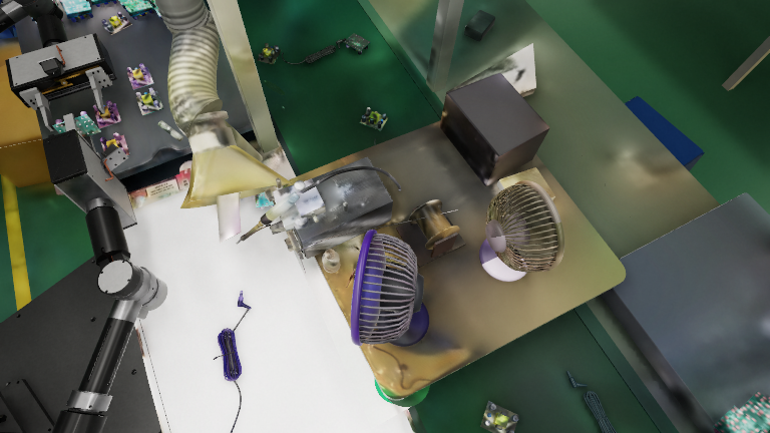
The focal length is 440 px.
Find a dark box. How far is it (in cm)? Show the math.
Pixel: (473, 120)
Endpoints: (463, 86), (523, 165)
Apparent size = √((523 - 463)² + (165 - 86)²) = 99 px
True size ≈ 18.4 cm
Depth = focal length × true size / apparent size = 440 × 18.4 / 99 = 81.8 cm
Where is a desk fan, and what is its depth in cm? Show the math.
Pixel: (504, 248)
Endpoints: (505, 189), (530, 272)
Apparent size = √((530 - 505)² + (272 - 189)²) = 87 px
True size ≈ 13.1 cm
Depth = focal length × true size / apparent size = 440 × 13.1 / 87 = 66.3 cm
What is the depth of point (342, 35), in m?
1.120
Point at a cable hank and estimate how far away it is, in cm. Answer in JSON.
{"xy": [600, 412], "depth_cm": 71.7}
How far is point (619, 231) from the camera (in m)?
0.887
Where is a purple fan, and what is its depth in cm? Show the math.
Pixel: (391, 289)
Endpoints: (390, 235), (390, 342)
Apparent size = 342 - 235 = 107 px
True size ≈ 13.2 cm
Depth = focal length × true size / apparent size = 440 × 13.2 / 107 = 54.3 cm
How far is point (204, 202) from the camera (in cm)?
75.2
